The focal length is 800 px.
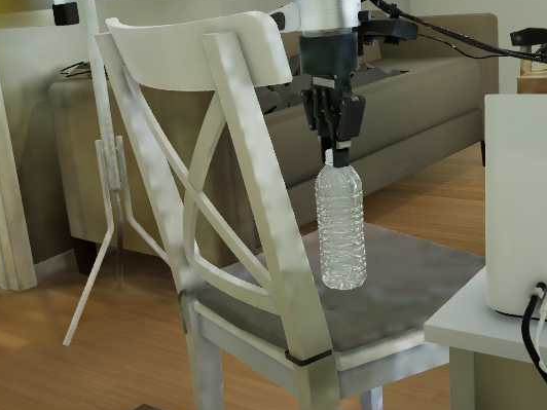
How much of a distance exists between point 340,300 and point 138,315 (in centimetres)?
136.4

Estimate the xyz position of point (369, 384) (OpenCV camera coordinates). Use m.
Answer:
(0.133, 0.250, 1.120)

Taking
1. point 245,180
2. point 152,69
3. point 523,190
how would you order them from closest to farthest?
point 523,190 → point 245,180 → point 152,69

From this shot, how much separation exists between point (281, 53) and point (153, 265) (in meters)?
2.053

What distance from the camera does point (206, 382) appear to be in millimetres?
1366

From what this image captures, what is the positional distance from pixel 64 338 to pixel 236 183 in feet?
2.245

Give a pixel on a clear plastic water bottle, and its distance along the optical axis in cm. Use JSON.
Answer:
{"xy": [345, 234], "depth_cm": 107.9}

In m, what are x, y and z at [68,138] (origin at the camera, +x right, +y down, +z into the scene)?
(-0.687, -0.224, 2.648)

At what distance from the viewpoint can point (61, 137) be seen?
267.3cm

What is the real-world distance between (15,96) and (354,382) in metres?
1.919

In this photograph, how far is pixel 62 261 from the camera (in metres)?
2.856

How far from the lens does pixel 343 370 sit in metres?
1.095

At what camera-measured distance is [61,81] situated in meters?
2.642

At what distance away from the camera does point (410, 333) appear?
112.8 cm

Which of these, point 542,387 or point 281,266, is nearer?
point 542,387

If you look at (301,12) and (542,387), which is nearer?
(542,387)

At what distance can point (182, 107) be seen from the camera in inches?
88.91

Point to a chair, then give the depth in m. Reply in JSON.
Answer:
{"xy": [136, 58], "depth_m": 1.075}

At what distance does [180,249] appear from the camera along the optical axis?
1.289 m
